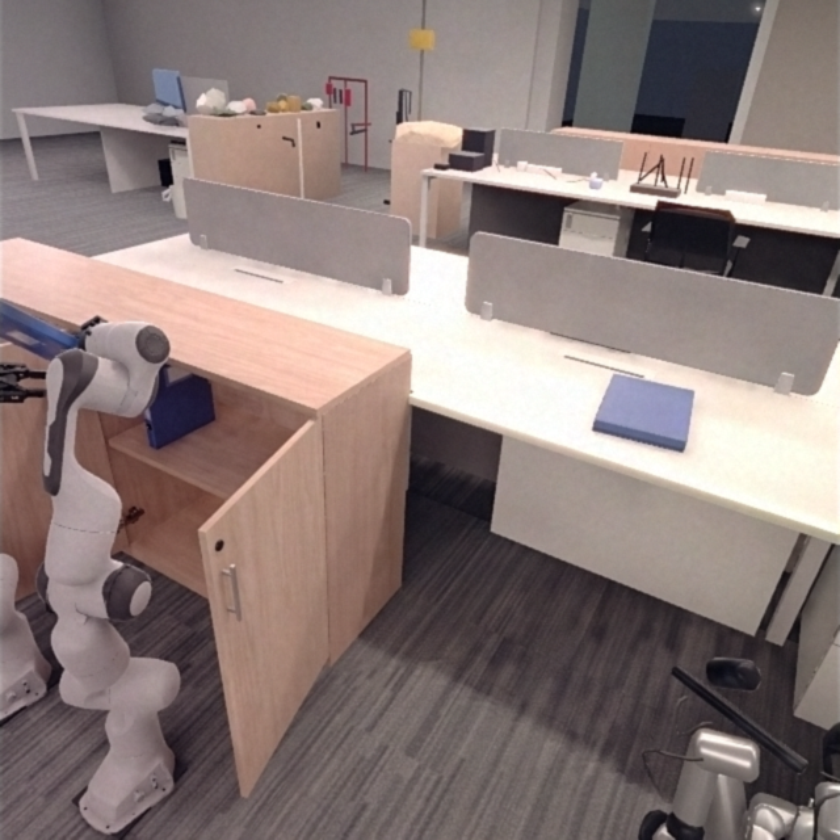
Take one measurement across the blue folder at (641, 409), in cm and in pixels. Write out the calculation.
Physical span ≈ 23.1 cm
Edge pixels: (602, 400), (690, 422)
Apparent span = √((690 - 602)² + (422 - 400)²) = 91 px
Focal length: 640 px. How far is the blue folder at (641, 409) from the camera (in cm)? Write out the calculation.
Distance = focal length × physical span / apparent span = 640 × 23.1 / 91 = 162.5 cm
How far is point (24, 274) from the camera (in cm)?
213.4
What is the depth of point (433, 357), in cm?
206.0
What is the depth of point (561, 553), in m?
2.33
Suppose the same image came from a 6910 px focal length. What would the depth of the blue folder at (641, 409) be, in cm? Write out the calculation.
Distance = focal length × physical span / apparent span = 6910 × 23.1 / 91 = 1754.1 cm
